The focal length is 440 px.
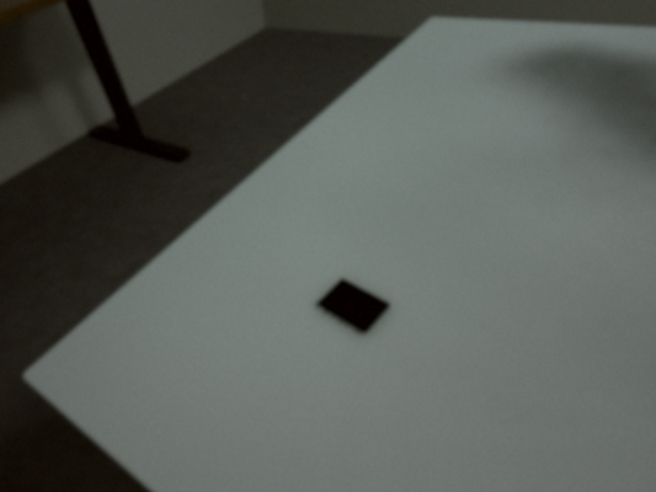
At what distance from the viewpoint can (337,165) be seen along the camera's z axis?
382 mm

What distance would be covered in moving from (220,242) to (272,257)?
0.147 feet

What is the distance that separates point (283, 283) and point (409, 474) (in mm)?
134

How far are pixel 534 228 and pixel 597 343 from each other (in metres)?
0.09

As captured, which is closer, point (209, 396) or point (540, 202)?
point (209, 396)

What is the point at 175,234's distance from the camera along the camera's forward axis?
1486mm

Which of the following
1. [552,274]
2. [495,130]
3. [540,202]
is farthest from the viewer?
[495,130]

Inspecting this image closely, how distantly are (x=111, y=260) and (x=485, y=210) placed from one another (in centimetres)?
137.9

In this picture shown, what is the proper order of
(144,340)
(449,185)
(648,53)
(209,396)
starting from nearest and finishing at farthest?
(209,396)
(144,340)
(449,185)
(648,53)

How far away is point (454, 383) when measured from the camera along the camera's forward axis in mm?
229

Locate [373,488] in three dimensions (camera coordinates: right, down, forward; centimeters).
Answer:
(1.9, 10.7, 19.4)

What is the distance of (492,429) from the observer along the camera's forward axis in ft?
0.69

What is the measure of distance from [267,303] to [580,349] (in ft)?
0.56

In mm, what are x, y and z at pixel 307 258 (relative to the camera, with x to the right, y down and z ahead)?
(-15, 9, 301)

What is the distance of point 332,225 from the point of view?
325 mm

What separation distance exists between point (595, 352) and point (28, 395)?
4.162 ft

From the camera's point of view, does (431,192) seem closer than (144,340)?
No

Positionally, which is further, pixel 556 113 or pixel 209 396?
pixel 556 113

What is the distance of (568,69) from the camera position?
47.7 centimetres

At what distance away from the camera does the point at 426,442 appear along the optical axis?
0.21 meters

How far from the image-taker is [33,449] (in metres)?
0.95

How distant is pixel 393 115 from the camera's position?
43.9cm

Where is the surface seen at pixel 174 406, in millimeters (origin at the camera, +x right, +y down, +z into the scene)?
(-83, 86, 225)
